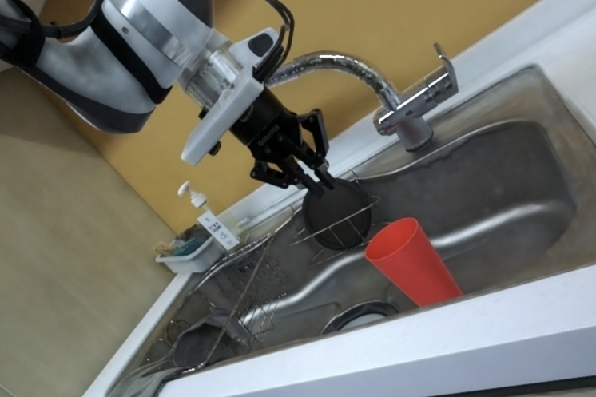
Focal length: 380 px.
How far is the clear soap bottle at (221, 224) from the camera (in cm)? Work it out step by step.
Real size ~ 14.7 cm
Edges: (202, 203), (242, 246)
Apparent size = sqrt((242 - 202)**2 + (246 - 203)**2) = 59 px
Depth = focal length * real size / apparent size = 380 * 14.7 / 59 = 94.7 cm
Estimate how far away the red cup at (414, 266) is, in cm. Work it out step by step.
Real size ~ 7.4 cm
Edges: (392, 281), (436, 253)
Apparent size = sqrt((436 - 392)**2 + (281 - 253)**2) = 52 px
Depth = focal length * real size / apparent size = 380 * 7.4 / 52 = 54.1 cm
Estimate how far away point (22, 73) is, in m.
1.054
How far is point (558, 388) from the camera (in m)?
0.315
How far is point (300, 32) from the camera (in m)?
0.756
